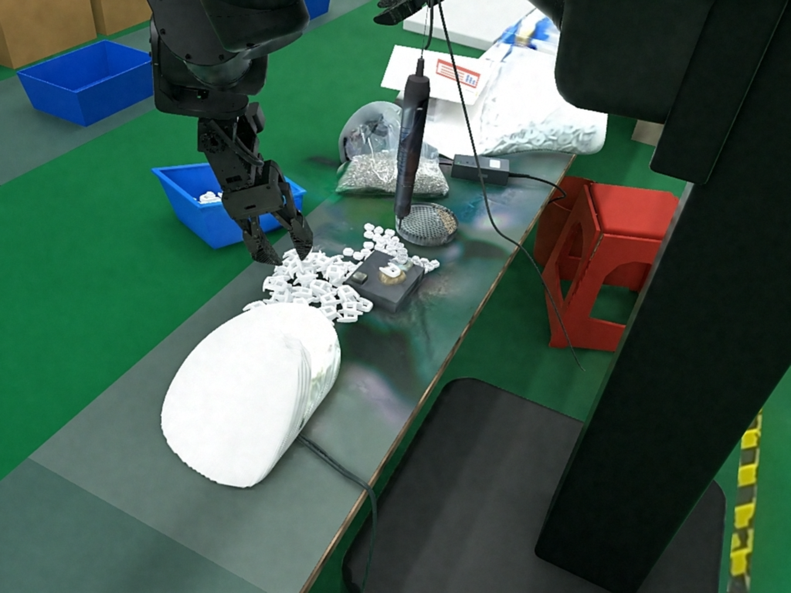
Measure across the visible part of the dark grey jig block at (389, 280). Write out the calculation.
Real span ≈ 9.6 cm
Endpoints: (364, 260), (409, 296)
Apparent span = √((409 − 364)² + (296 − 260)²) = 58 px
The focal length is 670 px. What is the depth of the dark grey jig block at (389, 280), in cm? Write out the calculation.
Depth = focal length × real span ÷ apparent span = 670 × 9.6 ÷ 58 = 110.9 cm
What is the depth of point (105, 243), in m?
1.074
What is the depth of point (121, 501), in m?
0.731
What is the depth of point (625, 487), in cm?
99.7
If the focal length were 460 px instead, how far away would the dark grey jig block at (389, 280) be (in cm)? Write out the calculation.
Depth = focal length × real span ÷ apparent span = 460 × 9.6 ÷ 58 = 76.1 cm
